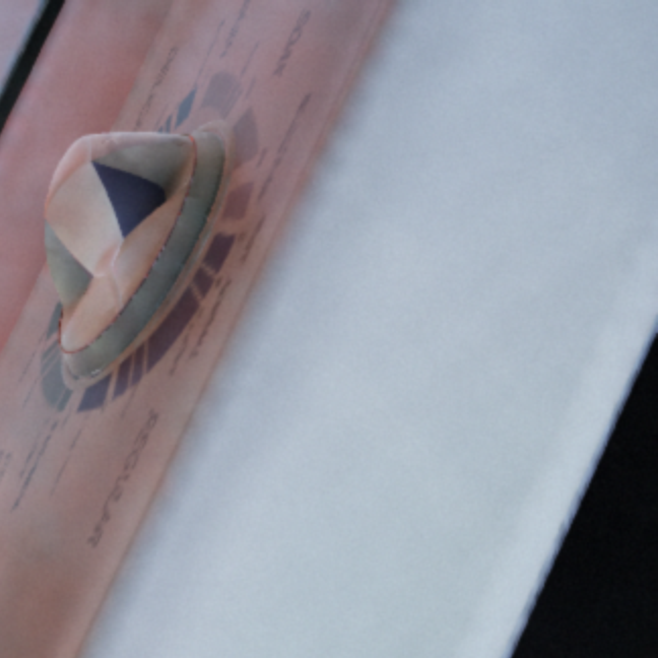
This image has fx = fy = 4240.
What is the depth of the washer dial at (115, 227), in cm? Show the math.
Actual size ~ 5.6 cm
Edges: (58, 341), (162, 134)
Size in the image = sqrt((162 - 58)**2 + (341 - 134)**2) = 232 px
Depth = focal length * actual size / size in the image = 4240 * 5.6 / 232 = 102.3 cm
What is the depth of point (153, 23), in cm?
110.5
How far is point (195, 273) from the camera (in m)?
0.95
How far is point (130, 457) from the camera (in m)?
0.93
